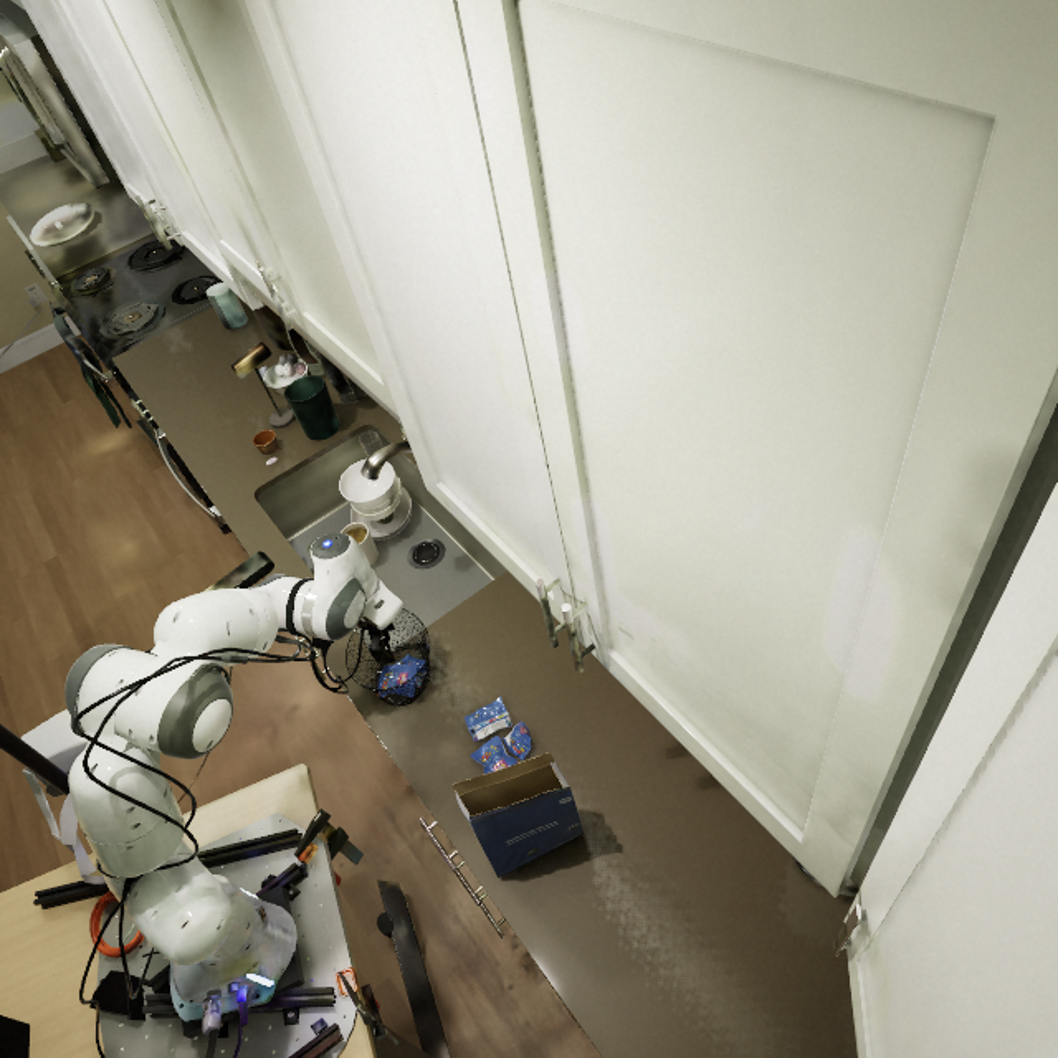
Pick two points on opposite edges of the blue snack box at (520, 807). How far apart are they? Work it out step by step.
Physical size ≈ 17.0 cm
Opposite edges: (474, 831), (568, 783)
Size in pixels = √((568 - 474)² + (831 - 783)²) = 106 px
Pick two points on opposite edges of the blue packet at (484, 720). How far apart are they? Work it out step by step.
Physical size ≈ 8.4 cm
Opposite edges: (467, 728), (506, 711)
Size in pixels = √((506 - 467)² + (728 - 711)²) = 43 px
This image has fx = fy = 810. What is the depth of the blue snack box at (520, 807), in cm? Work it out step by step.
Distance = focal length × physical size / size in pixels = 810 × 17.0 / 106 = 129.9 cm
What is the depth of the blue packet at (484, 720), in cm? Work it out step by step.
Distance = focal length × physical size / size in pixels = 810 × 8.4 / 43 = 158.2 cm
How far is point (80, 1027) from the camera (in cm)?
143.2
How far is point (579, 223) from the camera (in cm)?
61.1
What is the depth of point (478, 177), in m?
0.67
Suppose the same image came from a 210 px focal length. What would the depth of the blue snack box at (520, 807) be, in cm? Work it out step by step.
Distance = focal length × physical size / size in pixels = 210 × 17.0 / 106 = 33.7 cm
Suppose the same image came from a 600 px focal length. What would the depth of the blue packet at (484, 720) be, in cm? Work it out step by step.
Distance = focal length × physical size / size in pixels = 600 × 8.4 / 43 = 117.2 cm
